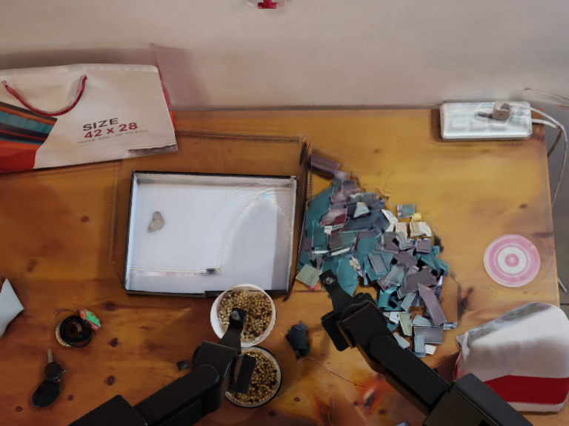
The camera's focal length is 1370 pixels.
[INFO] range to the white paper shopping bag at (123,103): 2.6m
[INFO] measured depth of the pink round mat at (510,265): 2.6m
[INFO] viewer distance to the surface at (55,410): 2.5m
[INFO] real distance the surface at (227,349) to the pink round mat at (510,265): 0.7m
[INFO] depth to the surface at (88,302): 2.6m
